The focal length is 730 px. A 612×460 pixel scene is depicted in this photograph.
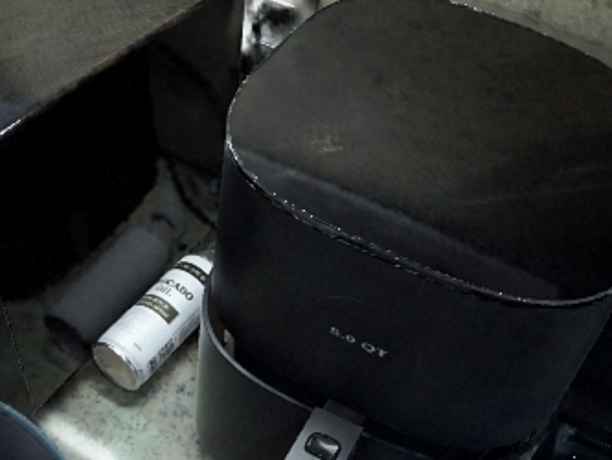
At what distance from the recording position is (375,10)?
503mm

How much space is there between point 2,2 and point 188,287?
0.283 metres

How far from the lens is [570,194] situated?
39.0 centimetres

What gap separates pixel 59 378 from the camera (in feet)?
1.849

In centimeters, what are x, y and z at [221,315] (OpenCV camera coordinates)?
(-5.4, 5.5, 46.8)

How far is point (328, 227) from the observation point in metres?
0.355

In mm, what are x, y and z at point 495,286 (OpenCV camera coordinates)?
(90, 26, 340)

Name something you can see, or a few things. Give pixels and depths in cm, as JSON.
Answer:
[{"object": "black appliance", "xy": [460, 148], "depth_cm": 40.6}, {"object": "white can", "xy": [142, 348], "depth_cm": 57.9}]

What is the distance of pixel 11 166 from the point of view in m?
0.410

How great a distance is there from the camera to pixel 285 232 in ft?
1.231

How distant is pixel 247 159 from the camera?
1.259ft

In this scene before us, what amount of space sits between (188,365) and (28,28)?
314mm

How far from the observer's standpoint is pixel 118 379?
0.602 meters

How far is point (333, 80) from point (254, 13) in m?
0.240
